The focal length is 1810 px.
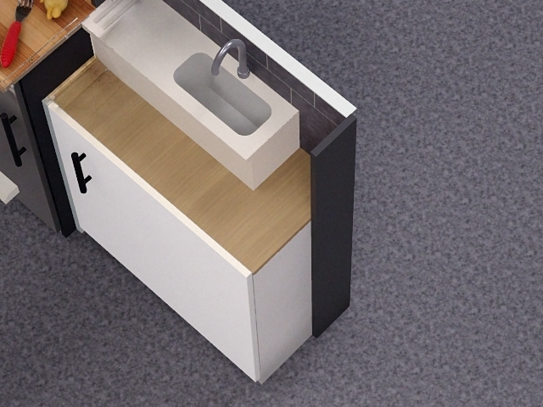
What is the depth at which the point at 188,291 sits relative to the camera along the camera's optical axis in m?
3.13

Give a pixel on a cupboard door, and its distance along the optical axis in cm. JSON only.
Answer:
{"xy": [148, 226], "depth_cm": 302.9}

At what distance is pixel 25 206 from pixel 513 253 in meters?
0.93

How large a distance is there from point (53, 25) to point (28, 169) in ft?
1.22

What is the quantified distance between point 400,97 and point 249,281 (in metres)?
0.80

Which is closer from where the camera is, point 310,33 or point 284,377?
point 284,377

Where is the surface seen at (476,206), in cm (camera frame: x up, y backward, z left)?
(-0.6, -340.8, -38.7)

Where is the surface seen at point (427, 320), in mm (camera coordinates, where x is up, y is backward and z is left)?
(-215, -3304, -285)

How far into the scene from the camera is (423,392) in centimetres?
324.2

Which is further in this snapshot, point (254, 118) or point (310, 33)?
point (310, 33)

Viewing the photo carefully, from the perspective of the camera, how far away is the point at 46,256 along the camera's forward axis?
3.38 m

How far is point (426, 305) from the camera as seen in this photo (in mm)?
3318

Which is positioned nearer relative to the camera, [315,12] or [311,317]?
[311,317]

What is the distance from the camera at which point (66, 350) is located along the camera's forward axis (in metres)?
3.29

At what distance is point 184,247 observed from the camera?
9.704ft

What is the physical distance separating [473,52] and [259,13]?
0.43 m

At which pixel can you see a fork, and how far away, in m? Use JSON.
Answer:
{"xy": [16, 25], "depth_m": 2.894}

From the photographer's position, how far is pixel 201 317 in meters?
3.19

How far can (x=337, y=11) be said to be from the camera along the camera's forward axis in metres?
3.61
